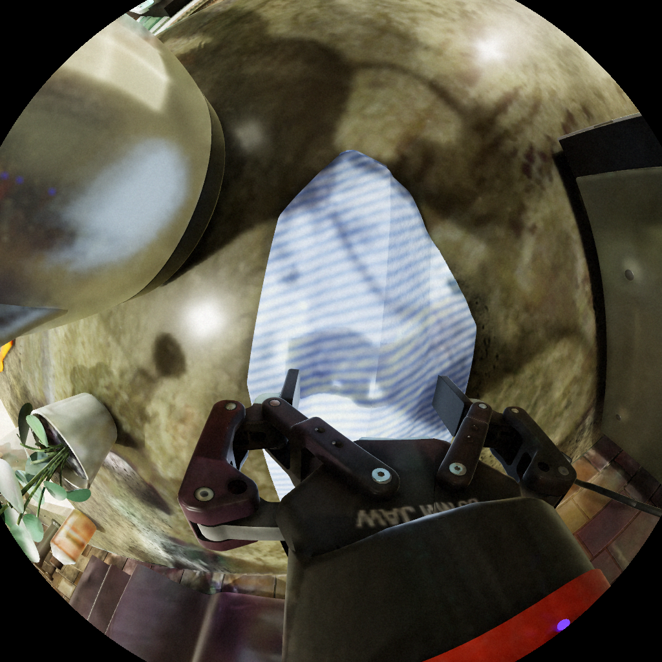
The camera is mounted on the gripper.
Depth ordering question: the surface at (505, 149) in front of the surface at (419, 548) relative to the camera?
A) No
B) Yes
-> A
Check: the surface at (436, 405) nearer than 80 millimetres to camera?
A) No
B) Yes
-> A
Need depth of the surface at (237, 97) from the camera.
A) 166 millimetres
B) 114 millimetres
-> B
How far is the surface at (419, 548) from the surface at (237, 97)?
A) 352 millimetres
B) 219 millimetres
-> B
Please verify whether the lens is less than 300 millimetres from the surface at (136, 388).
A) Yes
B) No
-> A
